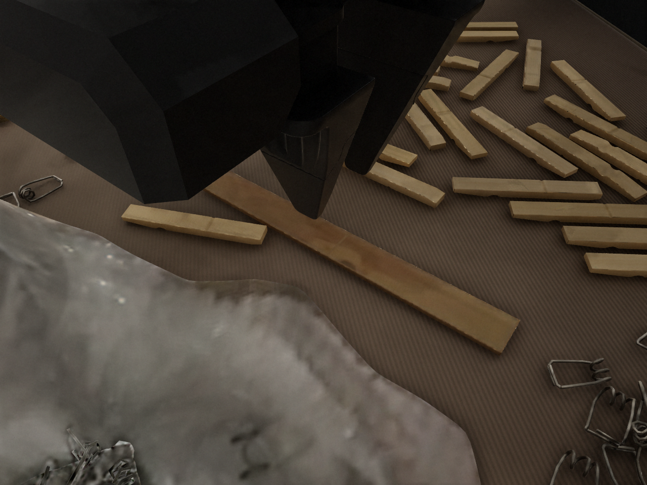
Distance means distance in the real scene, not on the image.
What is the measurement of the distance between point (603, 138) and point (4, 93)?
296 mm

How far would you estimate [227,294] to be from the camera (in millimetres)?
177

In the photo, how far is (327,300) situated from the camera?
20.8cm

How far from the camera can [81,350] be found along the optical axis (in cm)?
16.1

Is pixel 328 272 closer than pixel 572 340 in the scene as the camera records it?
No

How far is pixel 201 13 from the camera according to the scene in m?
0.081

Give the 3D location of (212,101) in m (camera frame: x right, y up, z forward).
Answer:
(-0.019, 0.024, 0.082)

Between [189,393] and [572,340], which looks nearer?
[189,393]

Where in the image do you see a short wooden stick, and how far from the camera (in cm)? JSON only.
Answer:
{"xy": [402, 155], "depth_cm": 26.9}

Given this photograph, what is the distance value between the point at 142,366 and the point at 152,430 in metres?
0.023

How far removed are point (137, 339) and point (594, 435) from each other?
0.162 m

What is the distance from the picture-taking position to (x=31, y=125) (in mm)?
99

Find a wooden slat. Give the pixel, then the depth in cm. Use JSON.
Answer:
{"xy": [443, 308], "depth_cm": 20.0}

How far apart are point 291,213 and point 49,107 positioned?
15.9 centimetres

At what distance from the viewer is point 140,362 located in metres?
0.173

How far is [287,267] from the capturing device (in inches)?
8.75

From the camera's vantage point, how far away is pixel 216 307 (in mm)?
176

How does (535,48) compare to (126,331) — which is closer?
(126,331)

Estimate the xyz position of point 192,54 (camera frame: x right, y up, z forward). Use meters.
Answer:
(-0.022, 0.031, 0.079)
